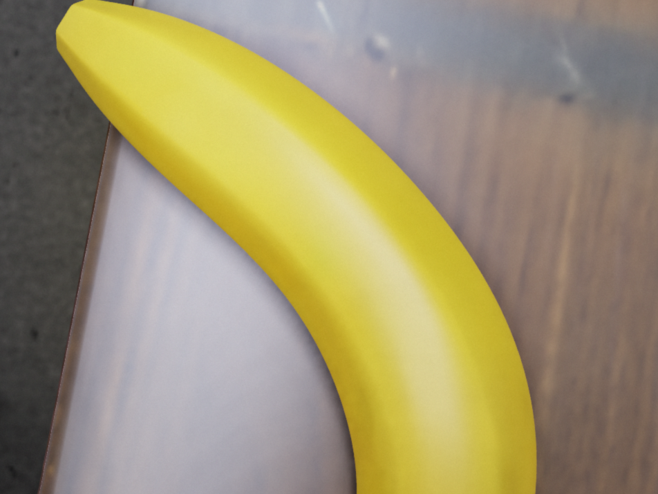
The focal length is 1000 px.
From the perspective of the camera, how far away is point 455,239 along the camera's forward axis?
20.8 cm

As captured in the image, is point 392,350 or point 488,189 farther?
point 488,189

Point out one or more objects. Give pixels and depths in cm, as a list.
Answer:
- yellow toy banana [457,414]: 19.3 cm

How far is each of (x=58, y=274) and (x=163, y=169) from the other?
35.81 inches

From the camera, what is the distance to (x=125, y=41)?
0.205m

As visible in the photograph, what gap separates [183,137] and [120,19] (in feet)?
0.099

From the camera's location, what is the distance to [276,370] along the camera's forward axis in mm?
228

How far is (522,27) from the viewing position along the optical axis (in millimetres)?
238

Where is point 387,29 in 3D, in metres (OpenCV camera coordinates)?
(0.014, -0.051, 0.236)

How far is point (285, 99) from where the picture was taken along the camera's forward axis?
0.202 m

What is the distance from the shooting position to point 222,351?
0.227 m

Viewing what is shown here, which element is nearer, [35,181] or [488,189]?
[488,189]

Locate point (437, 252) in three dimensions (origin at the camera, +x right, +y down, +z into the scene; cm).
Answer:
(2.2, 0.1, 19.9)

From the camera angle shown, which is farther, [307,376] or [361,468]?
[307,376]

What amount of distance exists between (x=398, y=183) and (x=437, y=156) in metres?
0.032

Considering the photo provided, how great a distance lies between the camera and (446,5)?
0.237 metres

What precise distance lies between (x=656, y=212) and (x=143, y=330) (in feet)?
0.401

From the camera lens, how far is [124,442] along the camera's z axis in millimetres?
224
